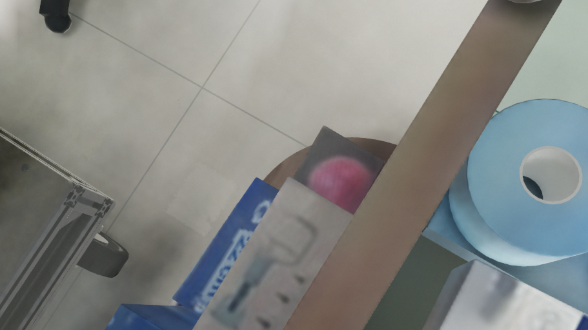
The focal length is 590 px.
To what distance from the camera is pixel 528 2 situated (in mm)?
127

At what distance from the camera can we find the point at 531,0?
0.126 meters

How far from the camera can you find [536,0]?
12.6cm

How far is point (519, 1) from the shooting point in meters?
0.127

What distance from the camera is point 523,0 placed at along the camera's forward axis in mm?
126
